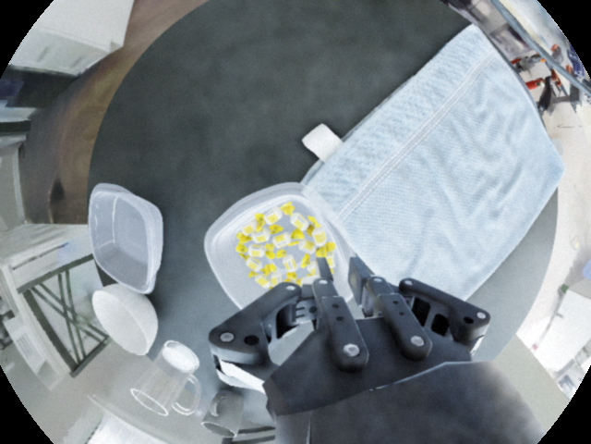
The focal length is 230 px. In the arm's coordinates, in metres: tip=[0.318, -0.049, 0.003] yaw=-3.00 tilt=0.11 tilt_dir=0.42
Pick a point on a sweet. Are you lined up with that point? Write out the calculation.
Sweet: at (290, 266)
Spot straight below the gripper: (331, 231)
Offset right in the picture ≈ -0.050 m
Offset up in the picture ≈ -0.064 m
Picture right, in the arm's axes = (cos(yaw), sin(yaw)) = (cos(-3.00), sin(-3.00)) = (-0.990, -0.141)
Picture up, in the arm's axes = (-sin(yaw), cos(yaw)) = (0.141, -0.990)
Move = offset right × picture right + offset up × picture up = -0.050 × (-0.990, -0.141) + (-0.064) × (0.141, -0.990) = (0.040, 0.070) m
Goal = tip + move = (0.318, -0.049) + (0.040, 0.070) = (0.358, 0.021) m
Length of the move = √(0.040² + 0.070²) = 0.081 m
Lined up (within 0.02 m)? 0.081 ≥ 0.02, so no
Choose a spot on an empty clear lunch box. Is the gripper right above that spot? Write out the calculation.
Empty clear lunch box: at (115, 223)
Spot straight below the gripper: (331, 231)
Offset right in the picture ≈ -0.395 m
Offset up in the picture ≈ -0.021 m (measured in the arm's xy plane; from this camera angle, the point appears above the landing spot)
Picture right, in the arm's axes = (cos(yaw), sin(yaw)) = (cos(-3.00), sin(-3.00)) = (-0.990, -0.141)
Picture up, in the arm's axes = (-sin(yaw), cos(yaw)) = (0.141, -0.990)
Move = offset right × picture right + offset up × picture up = -0.395 × (-0.990, -0.141) + (-0.021) × (0.141, -0.990) = (0.388, 0.076) m
Goal = tip + move = (0.318, -0.049) + (0.388, 0.076) = (0.706, 0.027) m
Length of the move = √(0.388² + 0.076²) = 0.395 m
Lined up (within 0.02 m)? 0.395 ≥ 0.02, so no
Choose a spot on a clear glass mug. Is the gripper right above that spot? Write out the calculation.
Clear glass mug: at (173, 355)
Spot straight below the gripper: (331, 231)
Offset right in the picture ≈ -0.296 m
Offset up in the picture ≈ -0.295 m
Picture right, in the arm's axes = (cos(yaw), sin(yaw)) = (cos(-3.00), sin(-3.00)) = (-0.990, -0.141)
Picture up, in the arm's axes = (-sin(yaw), cos(yaw)) = (0.141, -0.990)
Move = offset right × picture right + offset up × picture up = -0.296 × (-0.990, -0.141) + (-0.295) × (0.141, -0.990) = (0.251, 0.334) m
Goal = tip + move = (0.318, -0.049) + (0.251, 0.334) = (0.569, 0.285) m
Length of the move = √(0.251² + 0.334²) = 0.418 m
Lined up (within 0.02 m)? 0.418 ≥ 0.02, so no
